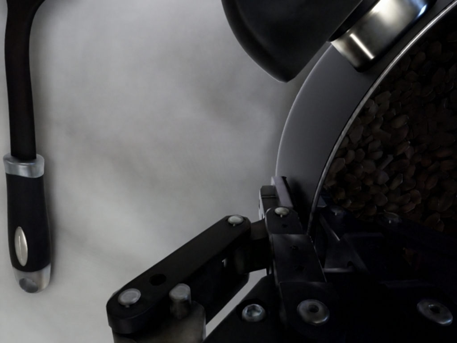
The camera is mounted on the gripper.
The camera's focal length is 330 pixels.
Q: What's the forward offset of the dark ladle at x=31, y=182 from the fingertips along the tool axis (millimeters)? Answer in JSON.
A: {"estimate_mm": 53}
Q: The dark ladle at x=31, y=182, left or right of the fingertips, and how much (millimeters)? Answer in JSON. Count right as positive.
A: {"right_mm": -166}
